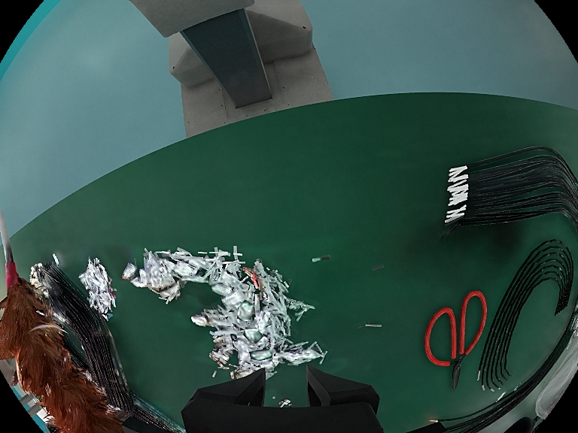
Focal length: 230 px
Work out how far the spot at <455, 191> is from the camera's viewpoint.
(1) 70 millimeters (2) 145 millimeters (3) 34 millimeters (4) 302 millimeters
(2)
Which is closest to the camera between the spot at <317, 77> and the spot at <129, 264>?
(1) the spot at <129, 264> (2) the spot at <317, 77>
(1)
Need the closer of the spot at <255, 101> and the red-handled scissors at <447, 310> to the camera.
(1) the red-handled scissors at <447, 310> (2) the spot at <255, 101>
(1)
The spot at <162, 413>: more than 90 millimeters from the lens or not?
(1) Yes (2) No
(1)
Tell me how far it is between the spot at <455, 191> and the brown feather duster at <52, 312>.
(1) 278 millimeters (2) 414 millimeters
(2)
The brown feather duster at <52, 312> — depth?
(1) 132 millimeters (2) 258 millimeters
(1)
How long would a straight line from the red-handled scissors at <447, 310> to the spot at <255, 101> be?
(1) 1130 millimeters (2) 704 millimeters
(2)
Between the spot at <232, 86> and the spot at <190, 270>, which is further from where the shot was taken?
(1) the spot at <232, 86> (2) the spot at <190, 270>
(1)
